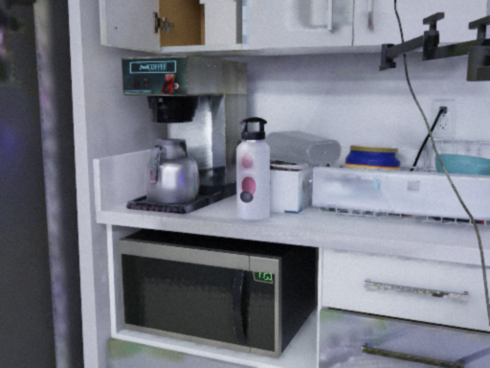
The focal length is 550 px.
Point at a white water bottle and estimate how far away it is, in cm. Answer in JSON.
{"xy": [248, 151], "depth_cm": 145.4}
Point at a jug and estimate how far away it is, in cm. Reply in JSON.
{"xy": [178, 177], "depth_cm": 161.6}
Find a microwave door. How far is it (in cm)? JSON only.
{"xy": [169, 276], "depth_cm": 162.1}
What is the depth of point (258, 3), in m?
1.652
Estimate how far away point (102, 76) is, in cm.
161.8
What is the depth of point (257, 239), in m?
1.432
